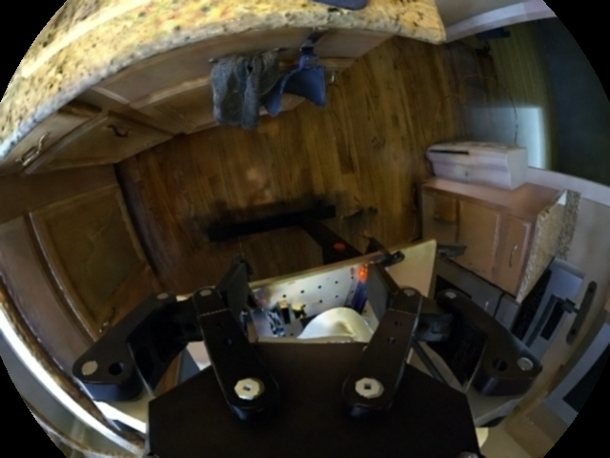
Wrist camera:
Measured from the fingertips, the towel hook located at (x=314, y=37) is thirty-two centimetres away.
The lateral offset of the dark grey towel located at (x=230, y=72) from the gripper fingertips is eleven centimetres left.
The approach-axis offset between the TCP and the blue hanging cloth located at (x=310, y=83) is thirty-five centimetres.
In the gripper frame, the blue hanging cloth located at (x=310, y=83)'s up/down displacement from the approach line is twenty-seven centimetres up.
Relative to the gripper, the blue hanging cloth located at (x=310, y=83) is on the right.
To line the gripper up with the spot at pixel (x=362, y=42), it needs to move ten centimetres right.
Along where the gripper points, the separation between its tips and the spot at pixel (x=334, y=52) is twenty-six centimetres.
For the jaws to point directly at the dark grey towel located at (x=230, y=72), the camera frame direction is up.
